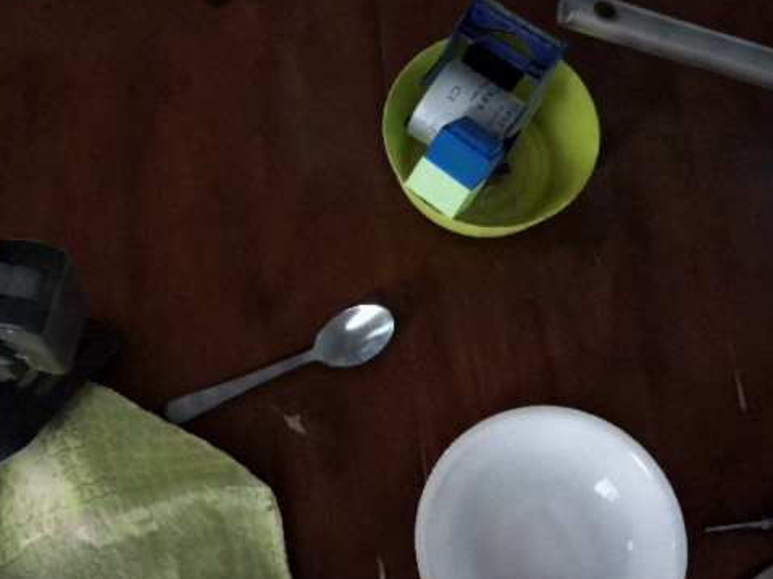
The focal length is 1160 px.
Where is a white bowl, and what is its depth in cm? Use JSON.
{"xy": [549, 521], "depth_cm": 61.5}
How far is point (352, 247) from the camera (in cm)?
66.3
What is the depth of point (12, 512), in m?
0.585
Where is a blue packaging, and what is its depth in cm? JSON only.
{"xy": [489, 73], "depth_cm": 64.9}
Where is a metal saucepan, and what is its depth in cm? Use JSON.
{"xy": [759, 66], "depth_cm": 61.3}
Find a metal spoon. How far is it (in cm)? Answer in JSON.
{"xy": [357, 328], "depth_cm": 64.2}
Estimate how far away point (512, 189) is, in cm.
67.4
